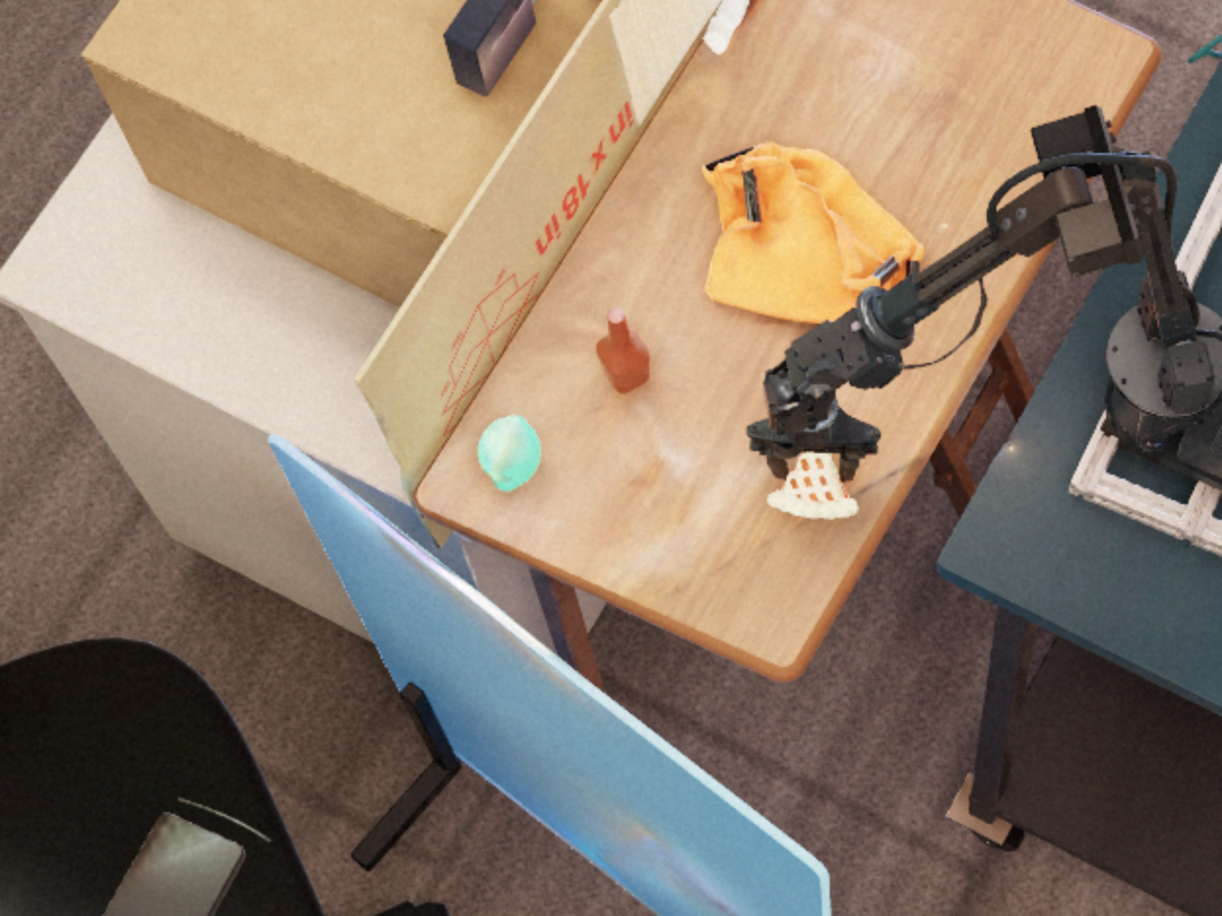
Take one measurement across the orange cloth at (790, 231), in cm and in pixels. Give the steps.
Real size ≈ 15.1 cm
Edge pixels: (721, 233), (907, 230)
Size in pixels = sqrt((907 - 721)^2 + (233 - 230)^2) = 186 px
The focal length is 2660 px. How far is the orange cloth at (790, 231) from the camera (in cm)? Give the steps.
Distance from the camera = focal length * real size / size in pixels = 2660 * 15.1 / 186 = 215.9 cm
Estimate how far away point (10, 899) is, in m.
2.22
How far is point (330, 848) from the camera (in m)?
2.78
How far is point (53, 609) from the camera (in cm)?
286.8
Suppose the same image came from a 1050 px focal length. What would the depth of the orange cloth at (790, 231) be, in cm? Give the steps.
Distance from the camera = focal length * real size / size in pixels = 1050 * 15.1 / 186 = 85.2 cm
